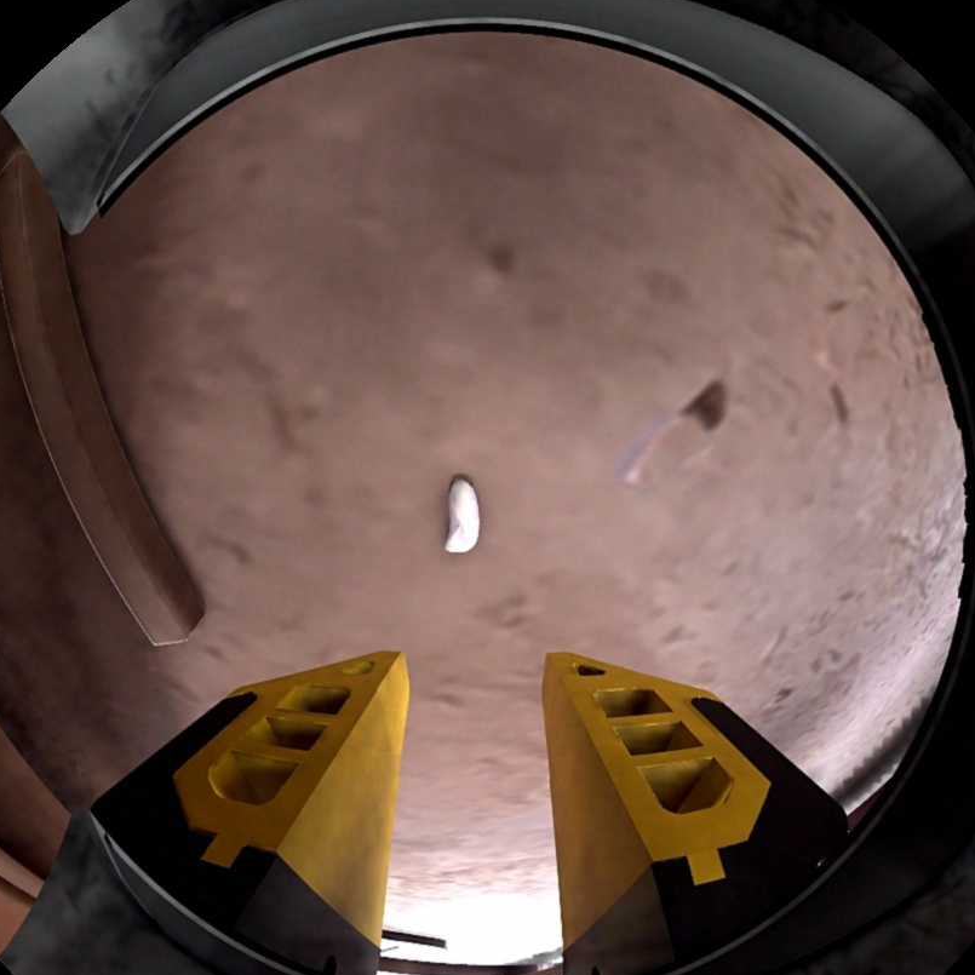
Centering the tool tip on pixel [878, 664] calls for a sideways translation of 26 cm to the right.
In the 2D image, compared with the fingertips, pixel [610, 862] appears lower.
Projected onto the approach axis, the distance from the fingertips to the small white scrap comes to 5 cm.
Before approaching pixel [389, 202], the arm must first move 3 cm to the left and 11 cm up.
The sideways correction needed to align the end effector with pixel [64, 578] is 22 cm to the left.
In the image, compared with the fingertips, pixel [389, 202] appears higher.
